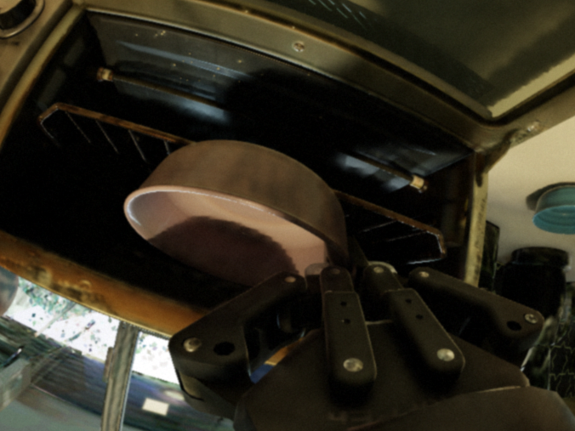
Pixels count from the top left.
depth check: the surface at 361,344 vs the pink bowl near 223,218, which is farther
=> The pink bowl near 223,218.
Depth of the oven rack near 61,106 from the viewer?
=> 6.4 inches.
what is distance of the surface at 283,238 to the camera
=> 8.1 inches.
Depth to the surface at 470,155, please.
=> 8.9 inches.
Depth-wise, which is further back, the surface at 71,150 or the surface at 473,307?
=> The surface at 71,150.
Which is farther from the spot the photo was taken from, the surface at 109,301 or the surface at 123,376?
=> The surface at 123,376.
